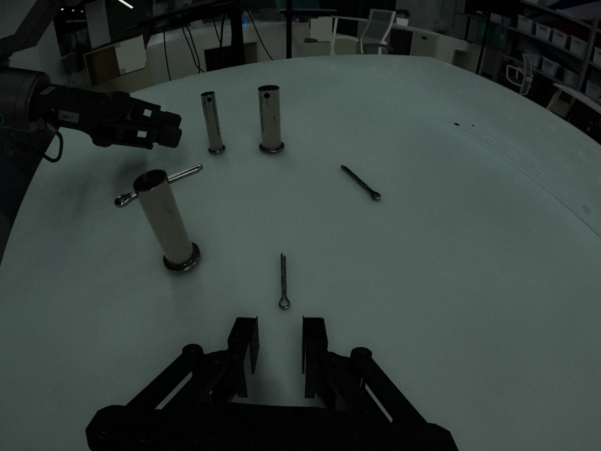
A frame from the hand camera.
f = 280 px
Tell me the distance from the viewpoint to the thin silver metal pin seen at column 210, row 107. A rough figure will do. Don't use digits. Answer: Nine inches.
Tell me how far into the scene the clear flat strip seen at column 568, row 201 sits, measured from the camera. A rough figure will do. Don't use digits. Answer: Nine inches.
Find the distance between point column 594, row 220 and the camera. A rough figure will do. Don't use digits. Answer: Eight inches.
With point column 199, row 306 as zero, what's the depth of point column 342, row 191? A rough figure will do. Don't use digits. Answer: Three inches.
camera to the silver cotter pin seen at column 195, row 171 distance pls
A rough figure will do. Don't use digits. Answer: Six inches.
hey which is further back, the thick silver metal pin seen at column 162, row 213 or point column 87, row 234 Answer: Point column 87, row 234.
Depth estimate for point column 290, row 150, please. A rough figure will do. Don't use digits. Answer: Eleven inches.
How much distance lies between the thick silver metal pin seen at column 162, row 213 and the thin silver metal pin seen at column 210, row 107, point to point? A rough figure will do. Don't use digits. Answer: Six inches.
